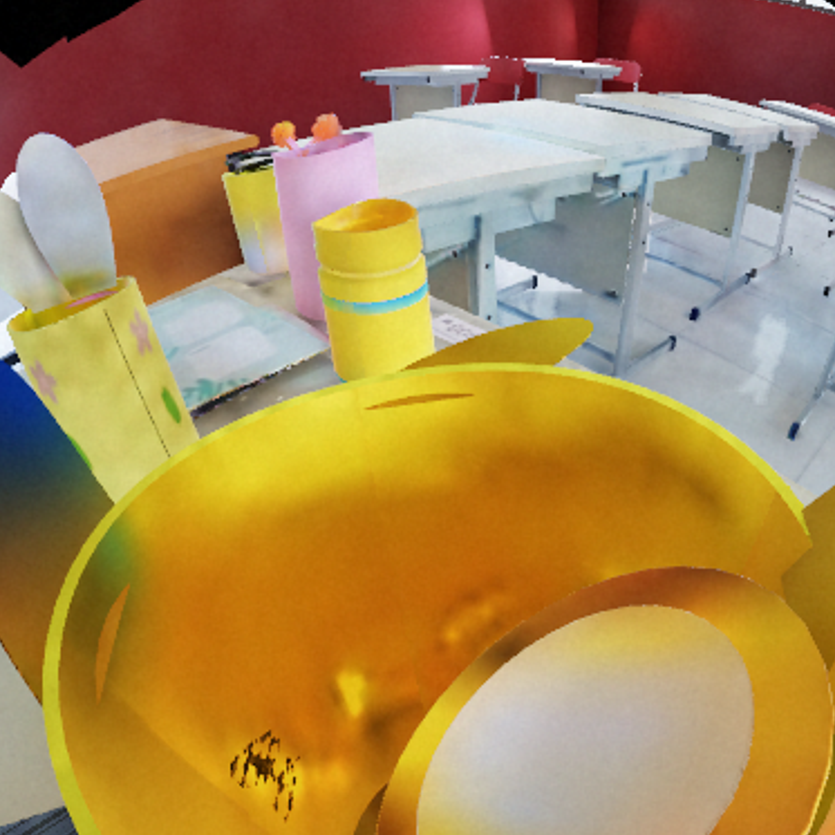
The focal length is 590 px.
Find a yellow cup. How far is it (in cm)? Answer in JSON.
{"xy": [392, 283], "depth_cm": 31.6}
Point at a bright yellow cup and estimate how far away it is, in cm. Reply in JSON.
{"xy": [437, 607], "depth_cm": 10.2}
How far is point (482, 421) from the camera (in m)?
0.073
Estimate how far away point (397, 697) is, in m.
0.121
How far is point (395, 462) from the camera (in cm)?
7.7
